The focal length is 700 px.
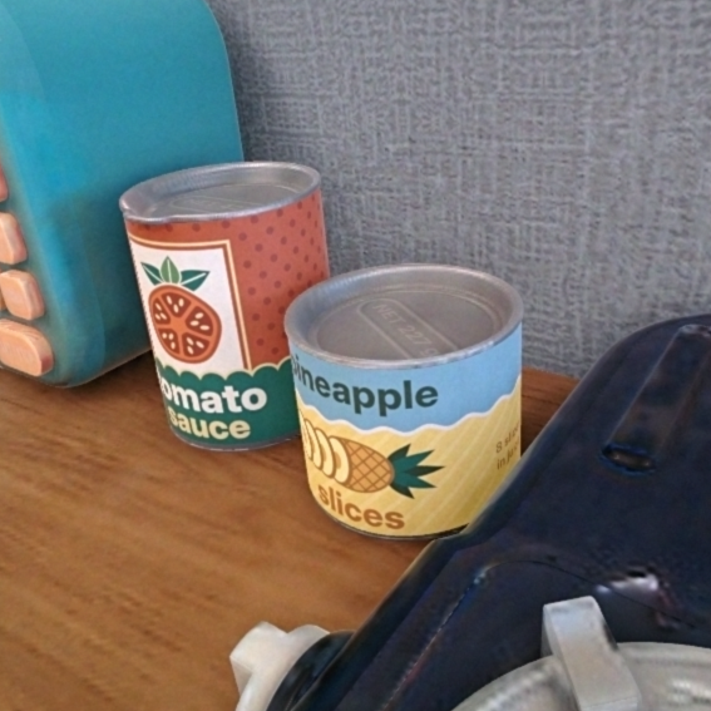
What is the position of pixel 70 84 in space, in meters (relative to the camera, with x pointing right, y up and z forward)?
(-0.094, 0.090, 0.231)

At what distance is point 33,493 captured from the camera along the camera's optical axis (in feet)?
0.77

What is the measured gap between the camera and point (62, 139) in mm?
233

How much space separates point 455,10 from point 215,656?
0.689ft

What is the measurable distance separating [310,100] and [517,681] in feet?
0.81

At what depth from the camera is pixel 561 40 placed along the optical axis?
21.7cm

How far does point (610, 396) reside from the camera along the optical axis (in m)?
0.17

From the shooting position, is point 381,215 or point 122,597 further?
point 381,215

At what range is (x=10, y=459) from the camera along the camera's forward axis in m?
0.25

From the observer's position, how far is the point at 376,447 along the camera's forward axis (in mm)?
184

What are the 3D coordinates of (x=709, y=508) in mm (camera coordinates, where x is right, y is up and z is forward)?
(68, -29, 134)

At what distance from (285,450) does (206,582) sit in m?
0.06

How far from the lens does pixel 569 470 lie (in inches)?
5.81

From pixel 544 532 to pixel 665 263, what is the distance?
134mm

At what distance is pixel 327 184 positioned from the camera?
30.3 centimetres

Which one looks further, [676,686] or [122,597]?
[122,597]

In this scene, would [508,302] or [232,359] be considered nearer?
[508,302]

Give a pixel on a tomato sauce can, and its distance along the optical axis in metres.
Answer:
(250, 270), 0.212 metres
